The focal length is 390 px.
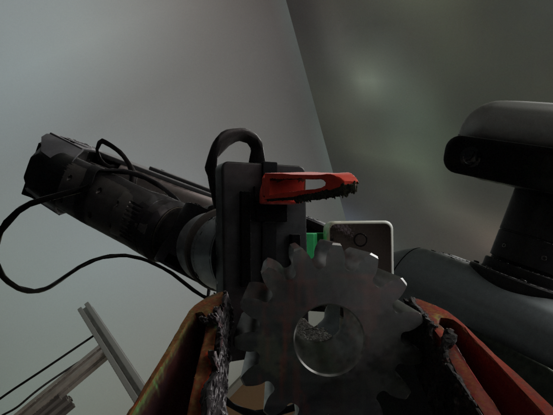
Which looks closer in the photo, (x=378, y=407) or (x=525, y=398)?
(x=525, y=398)

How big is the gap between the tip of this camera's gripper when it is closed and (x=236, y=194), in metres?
0.122

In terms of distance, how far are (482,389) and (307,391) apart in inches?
1.38

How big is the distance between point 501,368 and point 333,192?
0.291 feet

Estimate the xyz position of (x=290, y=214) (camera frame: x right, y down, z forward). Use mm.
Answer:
(8, 4, 225)

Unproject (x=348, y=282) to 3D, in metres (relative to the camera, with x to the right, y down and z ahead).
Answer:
(0.016, 0.017, 0.085)

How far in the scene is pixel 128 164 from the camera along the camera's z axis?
0.438 meters

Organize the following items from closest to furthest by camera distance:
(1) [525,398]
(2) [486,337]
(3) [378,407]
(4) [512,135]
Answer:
(1) [525,398] < (3) [378,407] < (2) [486,337] < (4) [512,135]

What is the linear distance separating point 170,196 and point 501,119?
33.2cm

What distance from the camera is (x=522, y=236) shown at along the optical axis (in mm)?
359

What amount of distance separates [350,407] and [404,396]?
0.012 m

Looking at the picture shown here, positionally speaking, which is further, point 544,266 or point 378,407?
point 544,266

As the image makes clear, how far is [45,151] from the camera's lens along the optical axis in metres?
0.431

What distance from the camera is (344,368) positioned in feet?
0.281

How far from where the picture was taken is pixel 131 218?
35.9 cm

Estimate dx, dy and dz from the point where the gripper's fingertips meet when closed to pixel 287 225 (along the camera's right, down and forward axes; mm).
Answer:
(-4, -18, 124)

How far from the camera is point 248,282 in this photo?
209 millimetres

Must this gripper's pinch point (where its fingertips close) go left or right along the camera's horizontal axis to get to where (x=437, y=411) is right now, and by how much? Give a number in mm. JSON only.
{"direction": "right", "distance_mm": 21}

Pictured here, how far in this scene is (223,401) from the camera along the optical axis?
0.238 feet

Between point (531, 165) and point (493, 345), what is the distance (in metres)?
0.159

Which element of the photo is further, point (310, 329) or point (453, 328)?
point (310, 329)

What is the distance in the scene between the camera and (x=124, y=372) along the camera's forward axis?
3.354 feet

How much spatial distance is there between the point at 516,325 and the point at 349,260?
0.998 feet

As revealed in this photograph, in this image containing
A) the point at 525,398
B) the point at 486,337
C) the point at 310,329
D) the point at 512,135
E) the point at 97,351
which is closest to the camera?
the point at 525,398

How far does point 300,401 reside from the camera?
0.275 ft

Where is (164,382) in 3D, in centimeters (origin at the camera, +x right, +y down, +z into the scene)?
(-2.0, 3.1, 6.8)

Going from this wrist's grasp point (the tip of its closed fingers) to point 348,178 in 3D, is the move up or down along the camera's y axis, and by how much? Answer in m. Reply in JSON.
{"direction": "up", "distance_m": 0.040}
